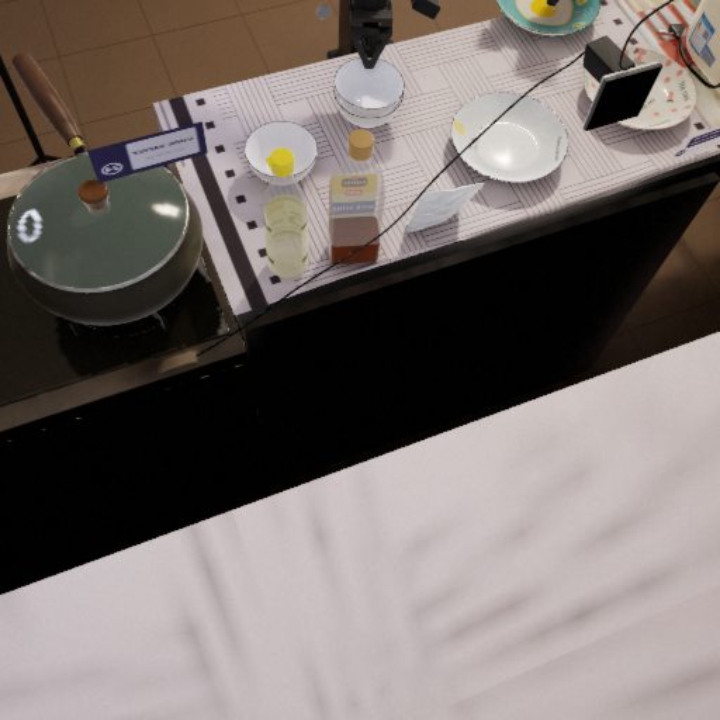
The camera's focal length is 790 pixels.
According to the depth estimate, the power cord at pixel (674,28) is 4.9 ft from the camera.
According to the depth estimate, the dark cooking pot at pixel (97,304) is 3.5 ft from the camera.
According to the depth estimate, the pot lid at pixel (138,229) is 3.6 ft from the camera.
